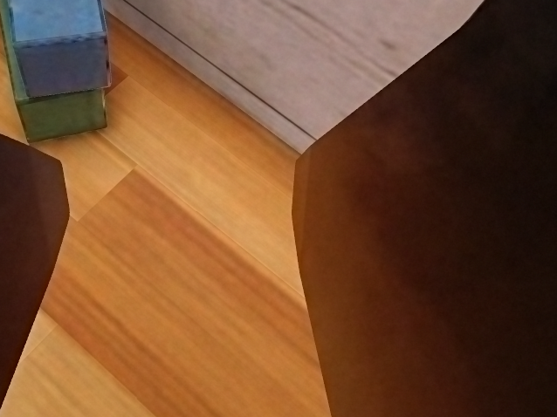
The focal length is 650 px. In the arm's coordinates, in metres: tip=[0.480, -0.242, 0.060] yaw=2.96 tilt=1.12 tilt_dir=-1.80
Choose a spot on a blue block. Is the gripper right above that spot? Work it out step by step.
Blue block: at (44, 29)
Spot straight below the gripper: (163, 349)
Gap right in the image ≈ -0.042 m
Gap up in the image ≈ 0.083 m
Image right, in the arm's axes = (cos(yaw), sin(yaw)) = (cos(2.96), sin(2.96)) = (-0.984, 0.181)
Image up, in the arm's axes = (-sin(yaw), cos(yaw)) = (-0.181, -0.984)
Move = gap right × image right + gap up × image up = -0.042 × (-0.984, 0.181) + 0.083 × (-0.181, -0.984) = (0.026, -0.089) m
Goal = tip + move = (0.480, -0.242) + (0.026, -0.089) = (0.506, -0.331) m
Length of the move = √(0.026² + (-0.089)²) = 0.093 m
Lined up (within 0.02 m)? 0.093 ≥ 0.02, so no
